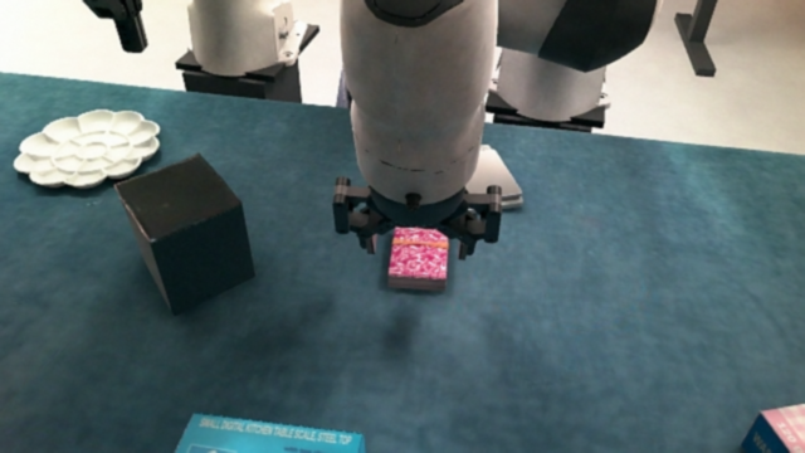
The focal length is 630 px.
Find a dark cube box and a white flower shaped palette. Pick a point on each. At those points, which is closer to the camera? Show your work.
Dark cube box: at (214, 252), depth ~ 60.2 cm
White flower shaped palette: at (106, 152), depth ~ 81.8 cm
Compare the depths: 60.2 < 81.8
Closer: dark cube box
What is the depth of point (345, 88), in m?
1.12
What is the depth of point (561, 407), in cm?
54.3
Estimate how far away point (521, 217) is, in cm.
73.9
